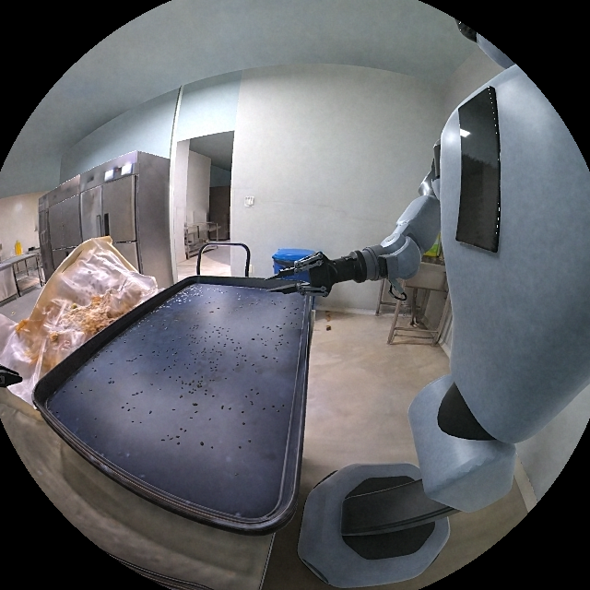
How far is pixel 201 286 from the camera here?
64.4 centimetres

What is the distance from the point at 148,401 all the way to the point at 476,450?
0.407 metres

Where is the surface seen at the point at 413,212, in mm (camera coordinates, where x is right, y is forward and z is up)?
(283, 449, 197)

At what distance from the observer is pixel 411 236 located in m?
0.450

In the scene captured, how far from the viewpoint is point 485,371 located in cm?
14.3

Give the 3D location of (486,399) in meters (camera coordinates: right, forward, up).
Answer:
(0.185, 0.139, -0.101)

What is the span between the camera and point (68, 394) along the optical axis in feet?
0.591

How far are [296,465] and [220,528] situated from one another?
0.309 feet

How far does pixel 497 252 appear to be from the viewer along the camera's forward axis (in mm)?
110

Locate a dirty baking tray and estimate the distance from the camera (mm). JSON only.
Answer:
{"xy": [191, 365], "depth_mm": 307}

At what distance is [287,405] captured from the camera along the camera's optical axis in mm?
255

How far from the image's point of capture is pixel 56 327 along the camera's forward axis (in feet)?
1.041

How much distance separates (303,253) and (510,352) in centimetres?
203.2

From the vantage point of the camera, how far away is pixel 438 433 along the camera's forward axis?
0.202 meters

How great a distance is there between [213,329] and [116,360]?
20.2cm

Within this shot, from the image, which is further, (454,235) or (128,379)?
(128,379)

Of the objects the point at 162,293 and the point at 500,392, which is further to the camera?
the point at 162,293

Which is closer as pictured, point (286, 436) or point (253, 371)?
point (286, 436)
